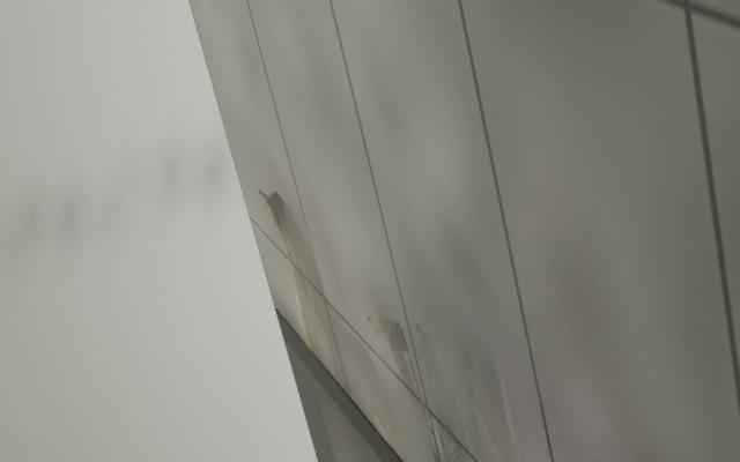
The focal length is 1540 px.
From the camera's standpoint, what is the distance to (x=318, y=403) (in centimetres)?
221.6

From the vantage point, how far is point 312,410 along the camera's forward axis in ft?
7.474

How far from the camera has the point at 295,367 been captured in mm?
2288

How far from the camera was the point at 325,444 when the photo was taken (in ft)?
7.470

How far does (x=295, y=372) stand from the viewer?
2301 millimetres
